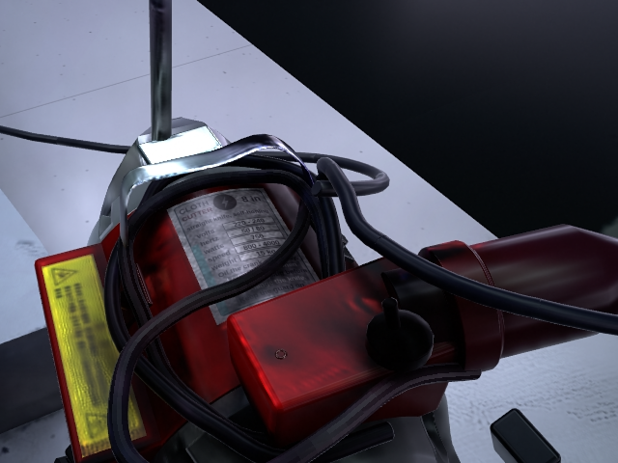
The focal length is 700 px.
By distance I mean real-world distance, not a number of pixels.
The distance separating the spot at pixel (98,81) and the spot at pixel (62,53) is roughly 0.15 m.
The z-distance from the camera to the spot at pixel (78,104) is 1.33 m.
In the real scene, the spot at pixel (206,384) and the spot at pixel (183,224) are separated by 0.09 m, point to point.
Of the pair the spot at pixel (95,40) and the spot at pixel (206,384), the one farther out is the spot at pixel (95,40).
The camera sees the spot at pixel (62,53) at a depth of 1.48 m.
